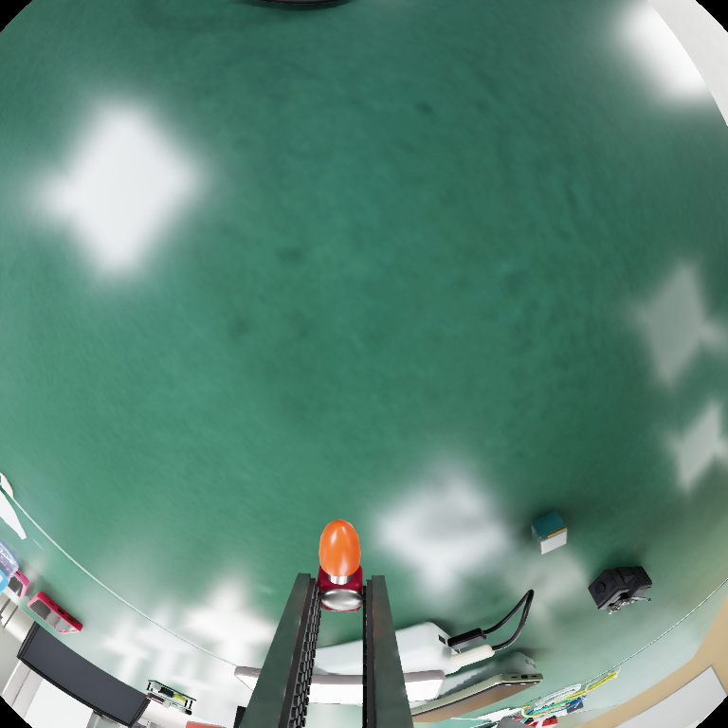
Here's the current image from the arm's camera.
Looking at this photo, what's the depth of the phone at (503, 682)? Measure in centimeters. 19.2 cm
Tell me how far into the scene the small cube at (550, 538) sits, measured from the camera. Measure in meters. 0.149 m
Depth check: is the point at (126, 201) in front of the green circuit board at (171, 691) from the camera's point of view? Yes
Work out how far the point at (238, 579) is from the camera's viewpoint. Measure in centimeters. 18.3 cm
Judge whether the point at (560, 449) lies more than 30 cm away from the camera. No
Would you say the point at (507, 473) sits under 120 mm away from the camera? No
